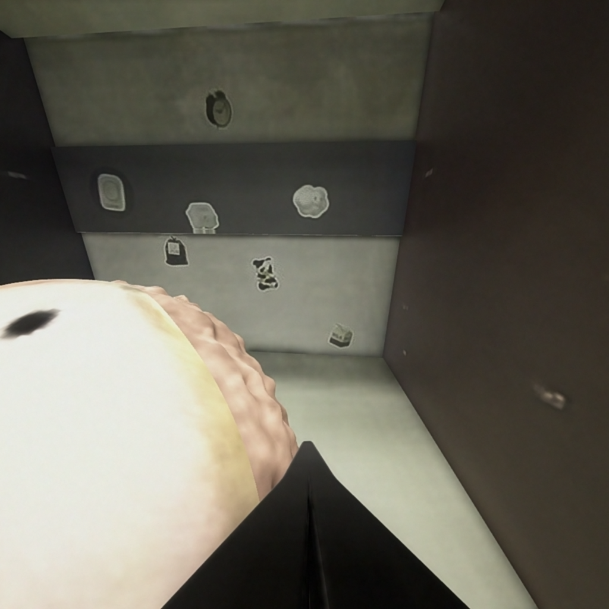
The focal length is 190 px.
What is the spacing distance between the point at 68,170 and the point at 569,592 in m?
0.606

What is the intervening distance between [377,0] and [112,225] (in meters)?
0.435

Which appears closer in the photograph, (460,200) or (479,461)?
(479,461)

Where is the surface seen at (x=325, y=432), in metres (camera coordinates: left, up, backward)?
(-0.022, -0.131, -0.190)

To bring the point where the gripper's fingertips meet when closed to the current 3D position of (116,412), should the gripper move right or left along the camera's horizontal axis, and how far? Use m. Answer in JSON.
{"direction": "left", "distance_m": 0.050}

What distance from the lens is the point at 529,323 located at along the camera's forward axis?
4.16 inches

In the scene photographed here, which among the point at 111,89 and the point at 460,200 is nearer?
the point at 460,200

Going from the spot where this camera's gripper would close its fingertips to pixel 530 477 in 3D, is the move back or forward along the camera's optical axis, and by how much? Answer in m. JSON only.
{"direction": "forward", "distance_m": 0.019}

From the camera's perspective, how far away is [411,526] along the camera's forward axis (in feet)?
0.412

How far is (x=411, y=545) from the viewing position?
0.117 meters

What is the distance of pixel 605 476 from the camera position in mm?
76

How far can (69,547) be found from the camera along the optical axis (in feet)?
0.123

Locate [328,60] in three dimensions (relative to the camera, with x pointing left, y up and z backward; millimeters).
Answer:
(-29, 298, -227)

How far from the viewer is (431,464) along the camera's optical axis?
0.163 m

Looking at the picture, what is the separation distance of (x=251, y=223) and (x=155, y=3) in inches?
8.97

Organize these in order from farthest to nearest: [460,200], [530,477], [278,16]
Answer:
[278,16] → [460,200] → [530,477]

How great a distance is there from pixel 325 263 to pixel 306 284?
46mm

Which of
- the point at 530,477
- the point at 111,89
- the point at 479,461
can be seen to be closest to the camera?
the point at 530,477

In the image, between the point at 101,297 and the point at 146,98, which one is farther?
the point at 146,98

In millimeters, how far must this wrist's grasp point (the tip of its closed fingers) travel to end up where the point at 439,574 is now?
119

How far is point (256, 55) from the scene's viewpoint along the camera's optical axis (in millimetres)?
230

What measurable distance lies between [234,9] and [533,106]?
0.307 meters

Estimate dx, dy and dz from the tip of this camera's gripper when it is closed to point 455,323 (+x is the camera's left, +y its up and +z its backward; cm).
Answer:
(-13.0, 5.1, -7.8)

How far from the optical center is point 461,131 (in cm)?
16.2

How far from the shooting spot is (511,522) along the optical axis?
4.39 inches

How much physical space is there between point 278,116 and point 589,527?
0.414 meters

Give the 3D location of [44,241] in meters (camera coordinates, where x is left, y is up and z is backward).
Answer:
(0.371, 0.090, -0.265)
